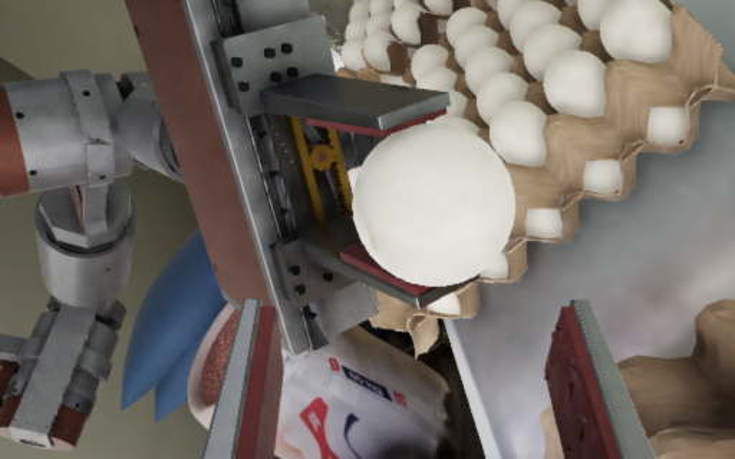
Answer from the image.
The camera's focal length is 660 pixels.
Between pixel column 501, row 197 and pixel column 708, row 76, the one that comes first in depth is pixel column 501, row 197.
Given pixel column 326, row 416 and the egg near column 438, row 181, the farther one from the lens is pixel column 326, row 416.
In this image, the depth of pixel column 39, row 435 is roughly 22.5in.
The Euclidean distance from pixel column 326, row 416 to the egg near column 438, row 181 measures 57.9in.
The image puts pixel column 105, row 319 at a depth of 26.2in.
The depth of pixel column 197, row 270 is 80.2in.
